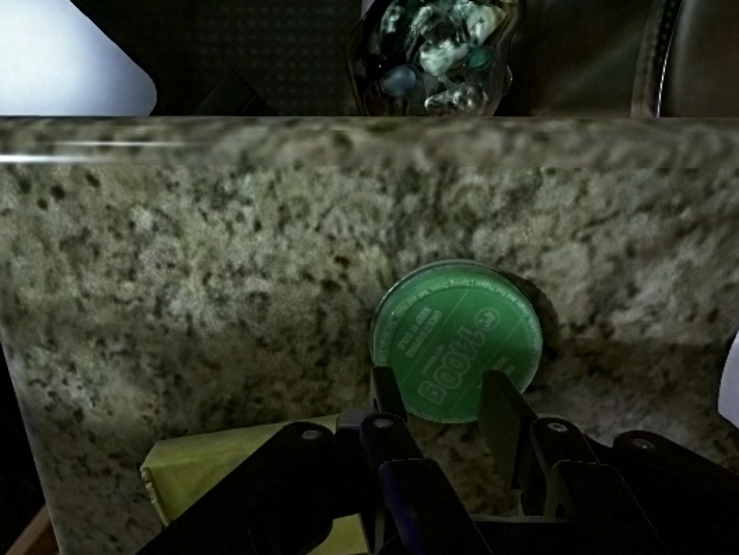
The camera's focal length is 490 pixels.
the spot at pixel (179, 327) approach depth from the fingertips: 2 inches
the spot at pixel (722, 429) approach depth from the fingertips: 2 inches
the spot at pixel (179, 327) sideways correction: 4 inches to the left
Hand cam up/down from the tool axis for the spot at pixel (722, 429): Down
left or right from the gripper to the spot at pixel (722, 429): Right
